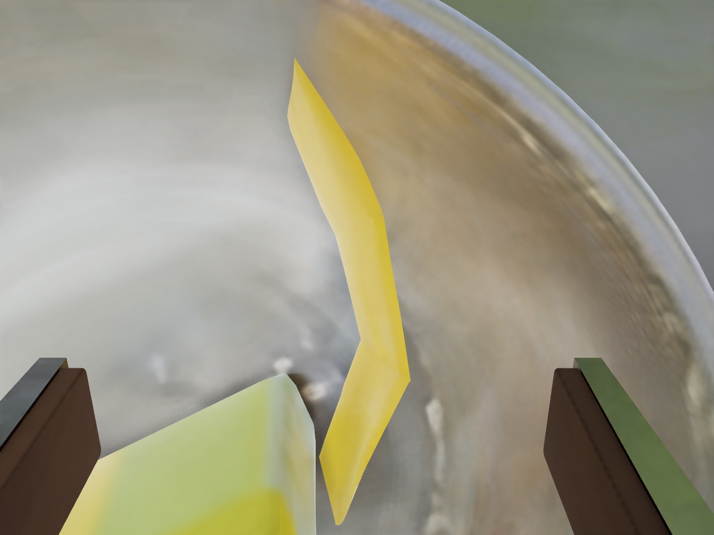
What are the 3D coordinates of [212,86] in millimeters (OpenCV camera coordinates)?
(-42, -53, 197)

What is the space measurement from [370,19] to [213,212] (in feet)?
0.363

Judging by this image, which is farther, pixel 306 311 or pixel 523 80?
pixel 306 311

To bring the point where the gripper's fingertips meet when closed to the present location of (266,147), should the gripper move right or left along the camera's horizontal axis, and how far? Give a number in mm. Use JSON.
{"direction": "left", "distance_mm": 24}

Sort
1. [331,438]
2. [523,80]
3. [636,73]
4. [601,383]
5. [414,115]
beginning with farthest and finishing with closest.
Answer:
[636,73] > [331,438] > [414,115] > [523,80] > [601,383]

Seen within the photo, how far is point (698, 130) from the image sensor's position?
261 mm

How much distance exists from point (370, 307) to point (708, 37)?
0.614 ft

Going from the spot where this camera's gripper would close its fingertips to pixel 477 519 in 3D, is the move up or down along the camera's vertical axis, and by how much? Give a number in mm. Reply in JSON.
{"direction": "down", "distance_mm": 71}

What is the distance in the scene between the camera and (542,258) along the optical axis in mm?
198

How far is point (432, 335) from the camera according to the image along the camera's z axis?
0.242 m

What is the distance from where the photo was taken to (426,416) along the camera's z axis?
0.247 metres

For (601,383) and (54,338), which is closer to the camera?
(601,383)

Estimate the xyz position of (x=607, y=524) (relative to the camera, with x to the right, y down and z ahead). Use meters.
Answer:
(0.027, 0.028, 0.073)

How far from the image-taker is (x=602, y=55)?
0.833 feet

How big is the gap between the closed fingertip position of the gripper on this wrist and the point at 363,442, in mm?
69

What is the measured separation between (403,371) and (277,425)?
6.2 centimetres

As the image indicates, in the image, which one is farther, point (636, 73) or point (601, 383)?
point (636, 73)

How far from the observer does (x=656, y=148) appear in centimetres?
25.9

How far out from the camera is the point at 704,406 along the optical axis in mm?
156

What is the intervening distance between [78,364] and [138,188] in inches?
2.46

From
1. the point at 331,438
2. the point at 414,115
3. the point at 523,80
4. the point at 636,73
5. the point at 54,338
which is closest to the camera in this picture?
the point at 523,80

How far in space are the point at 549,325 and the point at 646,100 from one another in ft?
0.346

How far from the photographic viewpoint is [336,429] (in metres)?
0.201

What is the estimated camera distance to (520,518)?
237mm

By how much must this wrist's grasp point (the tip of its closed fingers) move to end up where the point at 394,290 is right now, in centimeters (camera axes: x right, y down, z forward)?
(1.3, -1.5, 4.8)

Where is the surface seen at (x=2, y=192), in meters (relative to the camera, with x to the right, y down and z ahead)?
(-0.111, -0.023, 0.212)
